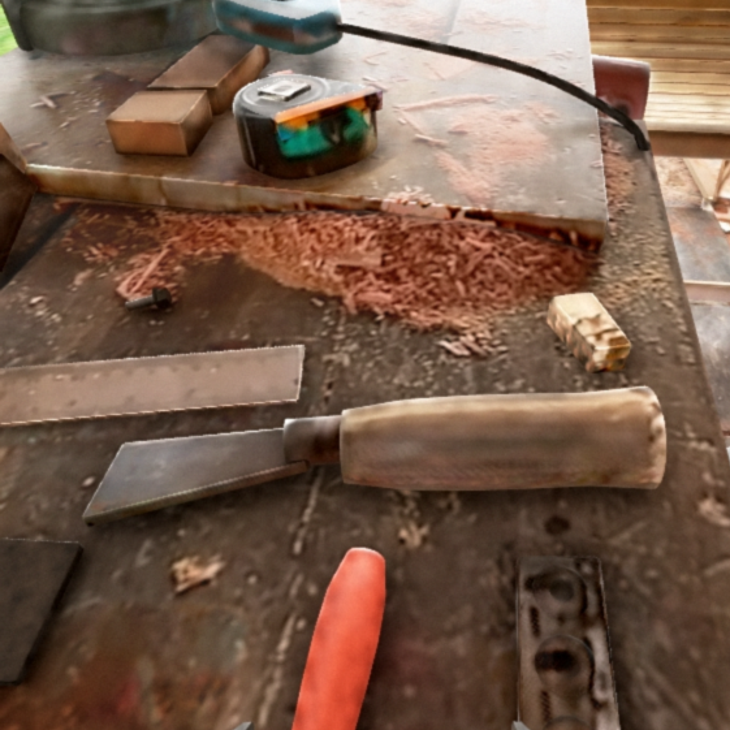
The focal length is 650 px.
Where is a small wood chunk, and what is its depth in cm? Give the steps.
Location: (612, 345)
Edges: (559, 295), (618, 369)
Size in pixels = sqrt((618 - 559)^2 + (369 - 295)^2) = 95 px
Physical size: about 4.8 cm
Distance = focal length * physical size / size in pixels = 650 * 4.8 / 95 = 32.8 cm
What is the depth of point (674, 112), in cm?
148.8
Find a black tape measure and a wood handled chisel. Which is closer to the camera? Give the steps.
Black tape measure: pixel (279, 133), depth: about 38.9 cm
Wood handled chisel: pixel (544, 422), depth: about 25.0 cm
Depths: 25.0 < 38.9
Closer: wood handled chisel
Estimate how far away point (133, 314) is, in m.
0.357
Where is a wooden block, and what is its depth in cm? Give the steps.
Location: (184, 116)
Edges: (105, 123), (213, 123)
Size in pixels = 213 - 105 = 108 px
Physical size: about 7.2 cm
Distance = focal length * physical size / size in pixels = 650 * 7.2 / 108 = 43.3 cm
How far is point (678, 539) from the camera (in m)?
0.257
